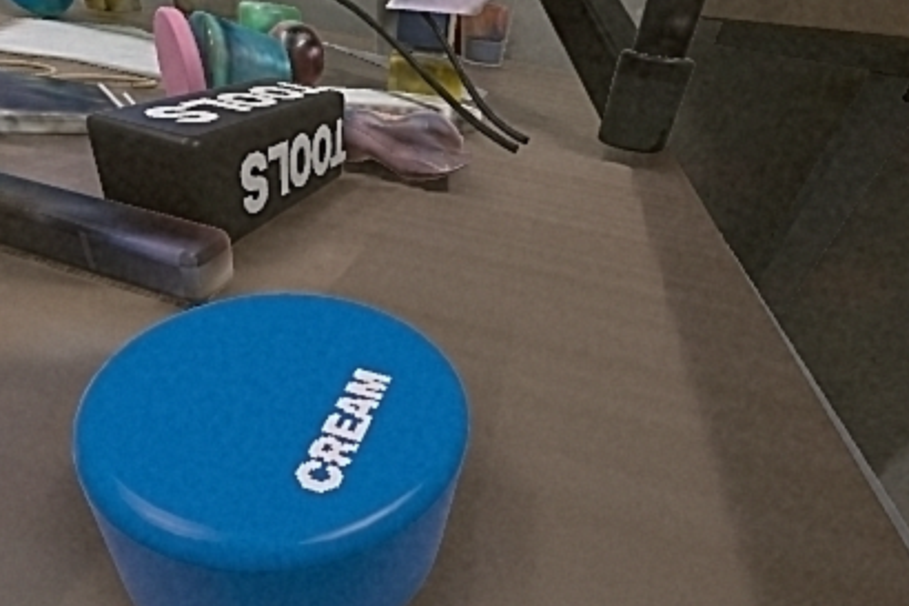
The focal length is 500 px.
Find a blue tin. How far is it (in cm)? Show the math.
Position in the image: (233, 442)
Edges: (109, 547), (465, 394)
Size in the image = sqrt((465 - 109)^2 + (547 - 394)^2) = 387 px
Physical size: about 5.3 cm
Distance = focal length * physical size / size in the image = 500 * 5.3 / 387 = 6.8 cm
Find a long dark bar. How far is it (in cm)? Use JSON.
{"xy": [98, 223], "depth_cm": 14.6}
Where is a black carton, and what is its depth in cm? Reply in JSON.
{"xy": [247, 185], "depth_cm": 17.6}
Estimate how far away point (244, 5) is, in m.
0.41
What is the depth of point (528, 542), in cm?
10.1
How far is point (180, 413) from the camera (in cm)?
7.2
